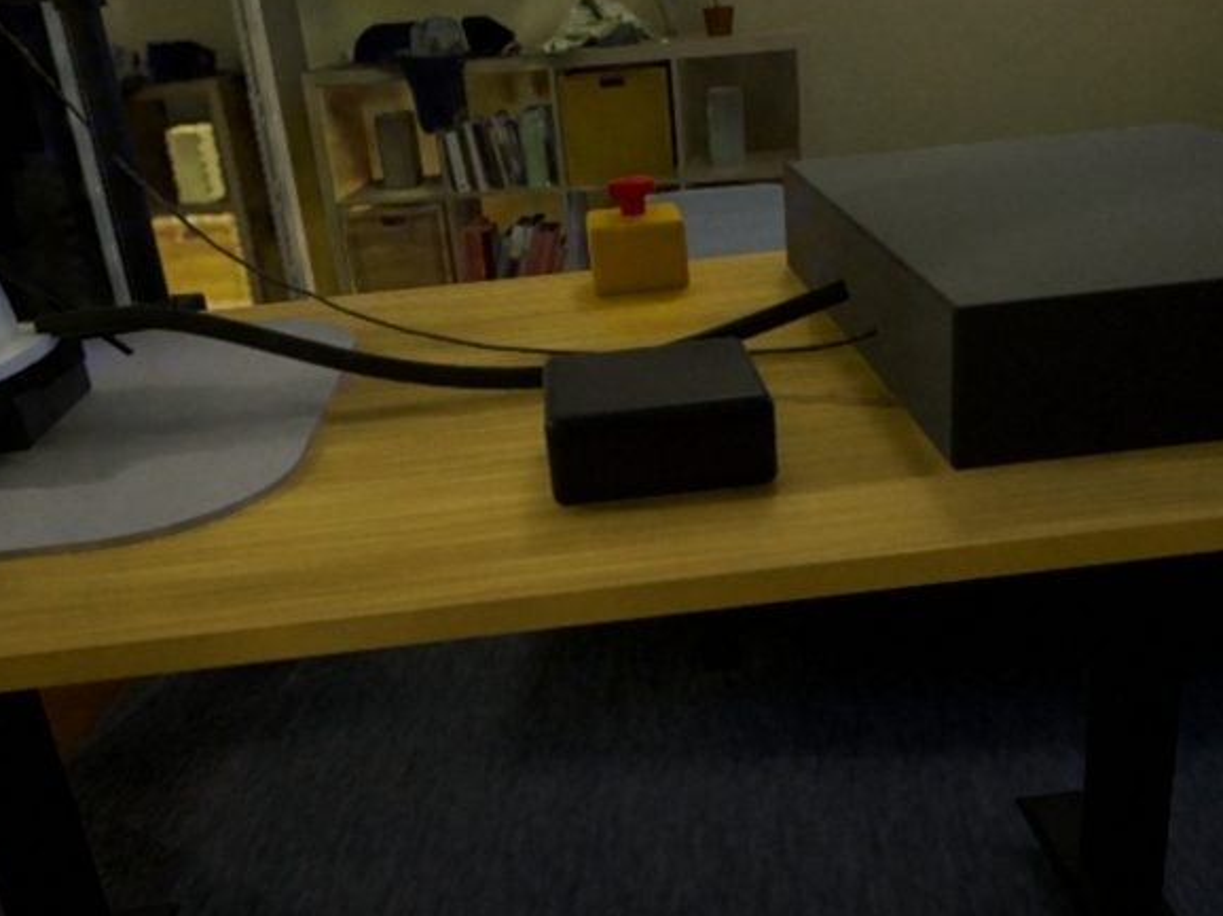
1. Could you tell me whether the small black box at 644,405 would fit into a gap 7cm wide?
no
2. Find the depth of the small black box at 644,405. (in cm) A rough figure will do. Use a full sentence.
The camera sees the small black box at 644,405 at a depth of 64cm.
